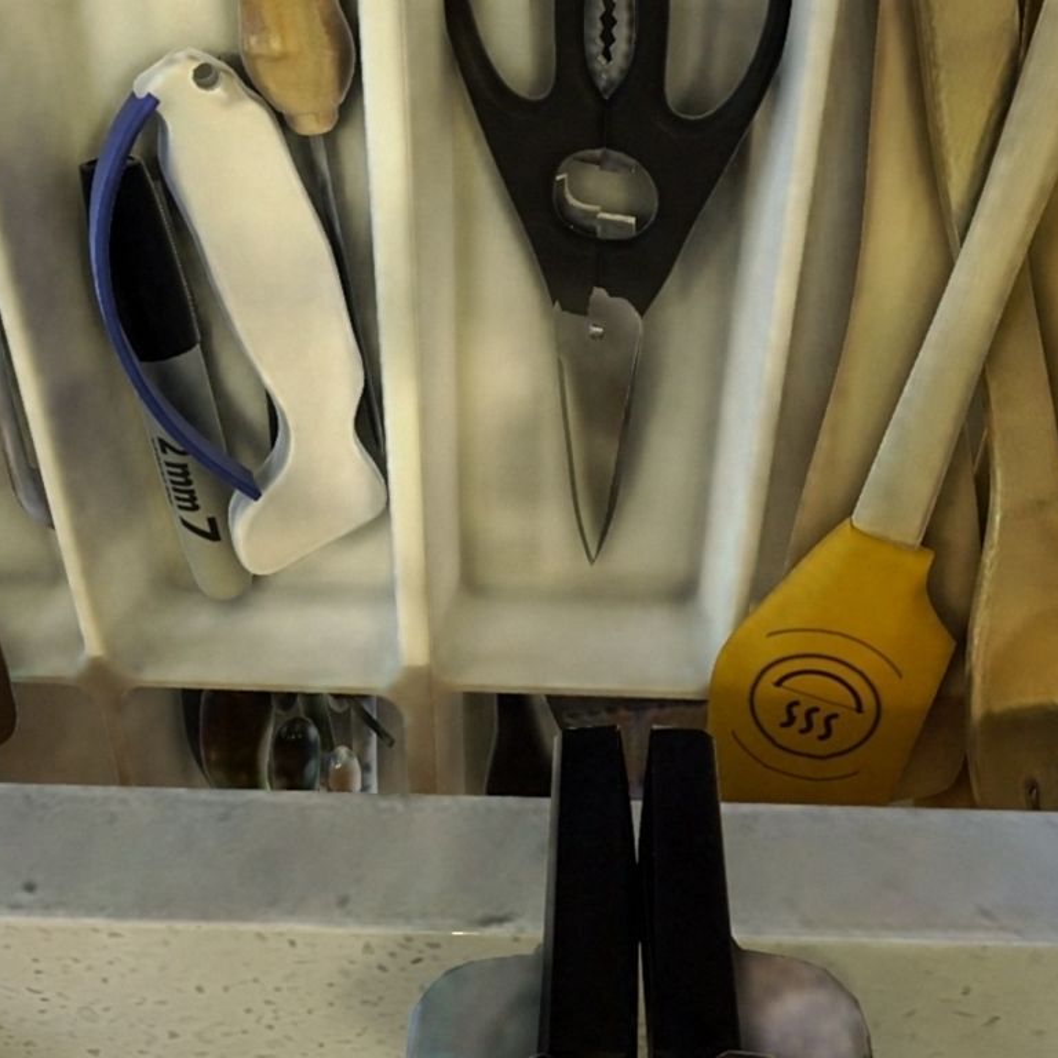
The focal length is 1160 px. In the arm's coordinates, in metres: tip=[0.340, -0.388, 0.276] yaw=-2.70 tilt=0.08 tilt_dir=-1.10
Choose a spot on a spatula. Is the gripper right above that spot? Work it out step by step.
Spatula: at (781, 706)
Spot straight below the gripper: (618, 194)
Offset right in the image ≈ 0.048 m
Offset up in the image ≈ -0.132 m
Image right, in the arm's axes = (cos(yaw), sin(yaw)) = (cos(-2.70), sin(-2.70)) = (-0.904, -0.427)
Image up, in the arm's axes = (-sin(yaw), cos(yaw)) = (0.427, -0.904)
Move = offset right × image right + offset up × image up = 0.048 × (-0.904, -0.427) + (-0.132) × (0.427, -0.904) = (-0.100, 0.099) m
Target = tip + move = (0.340, -0.388) + (-0.100, 0.099) = (0.240, -0.289) m
Distance to move = √((-0.100)² + 0.099²) = 0.141 m
Lined up (within 0.02 m)? 0.141 ≥ 0.02, so no
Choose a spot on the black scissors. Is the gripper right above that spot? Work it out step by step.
Black scissors: at (536, 132)
Spot straight below the gripper: (618, 194)
Offset right in the image ≈ -0.022 m
Offset up in the image ≈ 0.019 m
Image right, in the arm's axes = (cos(yaw), sin(yaw)) = (cos(-2.70), sin(-2.70)) = (-0.904, -0.427)
Image up, in the arm's axes = (-sin(yaw), cos(yaw)) = (0.427, -0.904)
Move = offset right × image right + offset up × image up = -0.022 × (-0.904, -0.427) + 0.019 × (0.427, -0.904) = (0.028, -0.008) m
Target = tip + move = (0.340, -0.388) + (0.028, -0.008) = (0.368, -0.396) m
Distance to move = √(0.028² + (-0.008)²) = 0.029 m
Lined up (within 0.02 m)? 0.029 ≥ 0.02, so no
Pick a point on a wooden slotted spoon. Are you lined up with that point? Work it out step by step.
Wooden slotted spoon: at (1042, 555)
Spot straight below the gripper: (618, 194)
Offset right in the image ≈ 0.114 m
Offset up in the image ≈ -0.082 m
Image right, in the arm's axes = (cos(yaw), sin(yaw)) = (cos(-2.70), sin(-2.70)) = (-0.904, -0.427)
Image up, in the arm's axes = (-sin(yaw), cos(yaw)) = (0.427, -0.904)
Move = offset right × image right + offset up × image up = 0.114 × (-0.904, -0.427) + (-0.082) × (0.427, -0.904) = (-0.138, 0.025) m
Target = tip + move = (0.340, -0.388) + (-0.138, 0.025) = (0.202, -0.363) m
Distance to move = √((-0.138)² + 0.025²) = 0.140 m
Lined up (within 0.02 m)? 0.140 ≥ 0.02, so no
